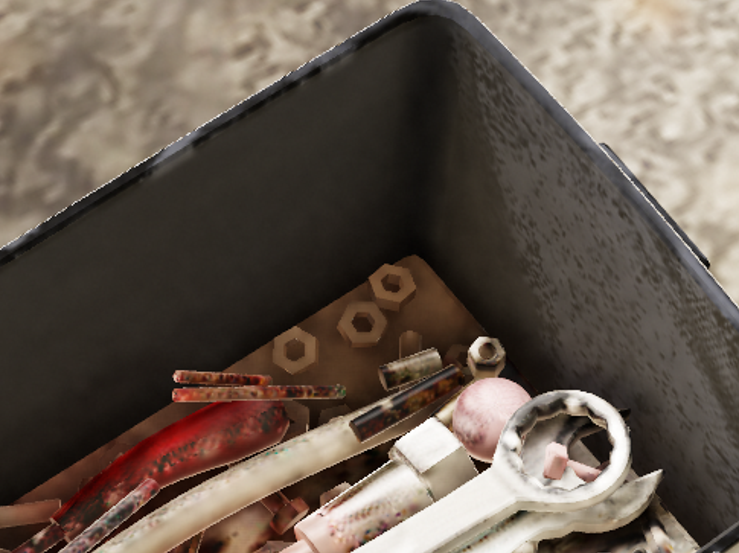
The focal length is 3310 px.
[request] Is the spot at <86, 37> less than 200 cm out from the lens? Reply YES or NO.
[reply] YES
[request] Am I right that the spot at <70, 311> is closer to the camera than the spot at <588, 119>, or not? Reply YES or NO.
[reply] YES
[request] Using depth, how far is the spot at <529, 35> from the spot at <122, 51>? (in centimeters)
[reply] approx 10.8 cm
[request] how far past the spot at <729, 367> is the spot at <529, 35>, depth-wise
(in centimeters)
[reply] Around 14.8 cm deeper.
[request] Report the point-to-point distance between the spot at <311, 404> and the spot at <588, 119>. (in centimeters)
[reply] roughly 12.3 cm
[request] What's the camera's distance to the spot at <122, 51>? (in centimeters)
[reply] 87.6 cm from the camera.
